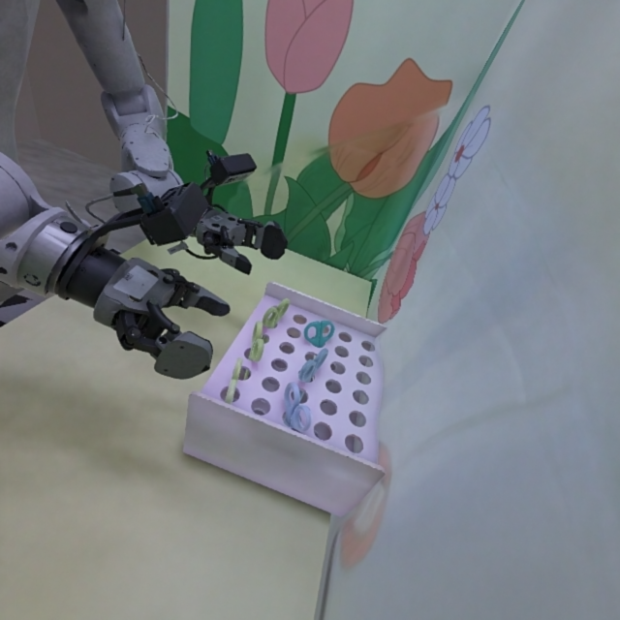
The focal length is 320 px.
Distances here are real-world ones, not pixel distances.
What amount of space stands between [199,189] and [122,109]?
1.867ft

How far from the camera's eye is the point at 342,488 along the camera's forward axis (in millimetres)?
417

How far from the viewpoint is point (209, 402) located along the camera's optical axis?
38.0 cm

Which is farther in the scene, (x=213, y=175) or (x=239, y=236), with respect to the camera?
(x=239, y=236)

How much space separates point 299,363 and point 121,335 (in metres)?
0.268

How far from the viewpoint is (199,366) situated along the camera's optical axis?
1.055 feet

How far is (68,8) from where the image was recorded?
20.86 inches

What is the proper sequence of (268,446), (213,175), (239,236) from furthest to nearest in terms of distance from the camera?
(239,236) → (213,175) → (268,446)

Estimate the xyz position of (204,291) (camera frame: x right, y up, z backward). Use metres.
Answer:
(-0.124, 0.022, -0.381)

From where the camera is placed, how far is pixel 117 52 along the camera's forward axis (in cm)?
59.4

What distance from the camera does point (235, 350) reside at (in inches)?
19.20

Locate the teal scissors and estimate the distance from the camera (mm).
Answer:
(318,325), 533 mm

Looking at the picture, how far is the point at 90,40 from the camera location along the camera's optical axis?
22.21 inches

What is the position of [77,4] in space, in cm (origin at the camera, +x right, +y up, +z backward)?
(-37.5, 49.4, -52.4)

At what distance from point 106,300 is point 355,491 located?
0.360 meters

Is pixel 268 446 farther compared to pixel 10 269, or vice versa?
pixel 268 446

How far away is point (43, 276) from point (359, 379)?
19.46 inches

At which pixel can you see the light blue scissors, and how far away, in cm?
(293, 417), 41.3 cm

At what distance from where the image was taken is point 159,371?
1.050ft

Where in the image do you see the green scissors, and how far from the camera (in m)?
(273,319), 0.536 m
